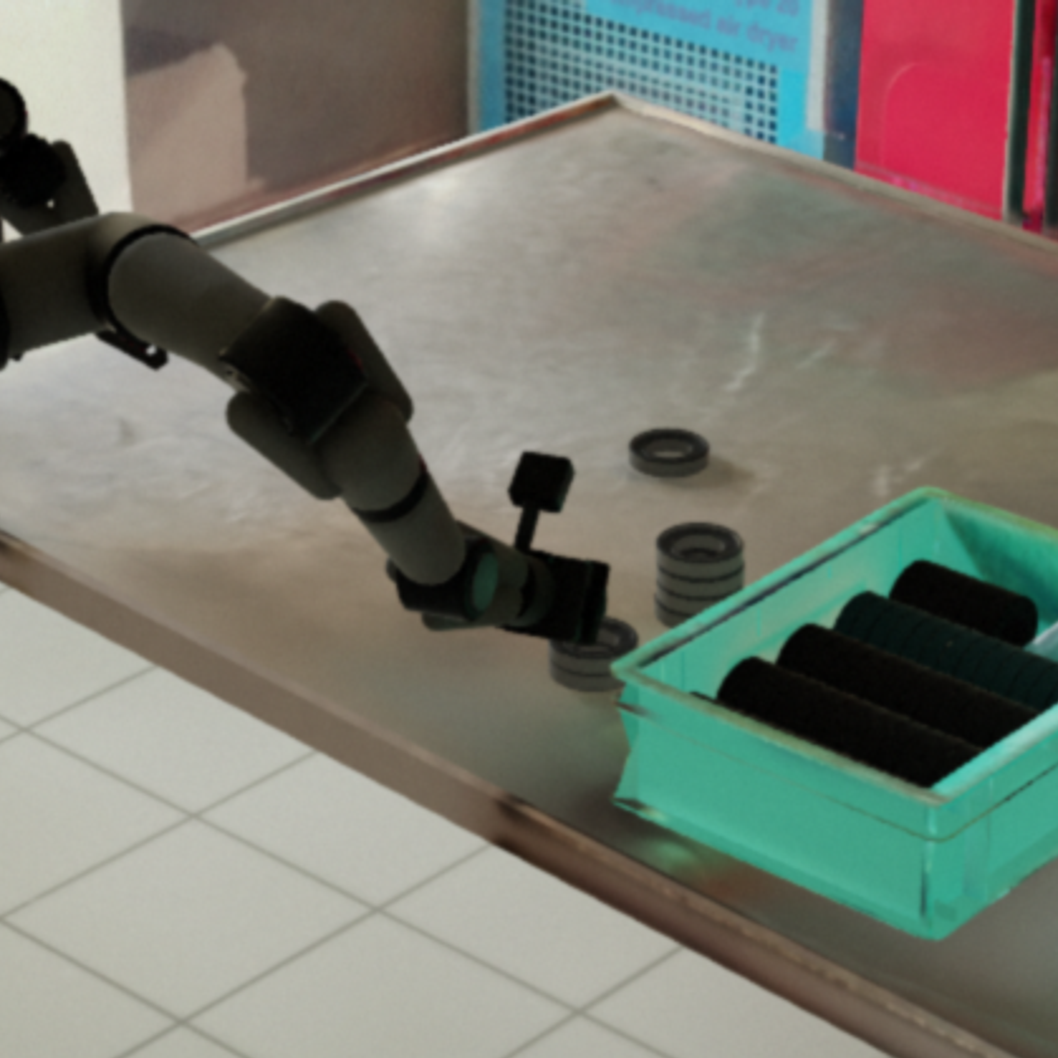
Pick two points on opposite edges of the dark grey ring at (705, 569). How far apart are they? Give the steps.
Physical span ≈ 7.1 cm
Edges: (656, 550), (741, 550)
Span in pixels = 741 - 656 = 85 px
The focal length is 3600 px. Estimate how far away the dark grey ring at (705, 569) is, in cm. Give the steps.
Depth = focal length × physical span / span in pixels = 3600 × 7.1 / 85 = 300.7 cm
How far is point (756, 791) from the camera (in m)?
2.674
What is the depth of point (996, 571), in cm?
296.0
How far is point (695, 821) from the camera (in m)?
2.730
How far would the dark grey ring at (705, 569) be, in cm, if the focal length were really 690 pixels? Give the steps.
Depth = focal length × physical span / span in pixels = 690 × 7.1 / 85 = 57.6 cm
